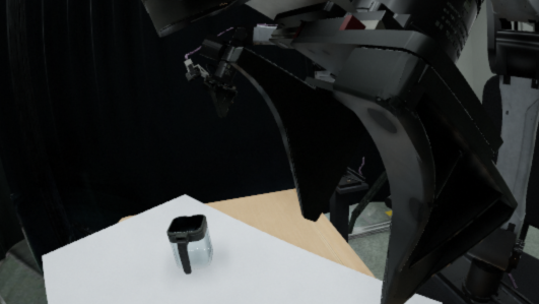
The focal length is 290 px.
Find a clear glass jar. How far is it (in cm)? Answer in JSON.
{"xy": [194, 248], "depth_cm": 53.4}
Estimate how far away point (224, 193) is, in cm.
185.9
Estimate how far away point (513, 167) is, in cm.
27.7
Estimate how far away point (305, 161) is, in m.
0.181
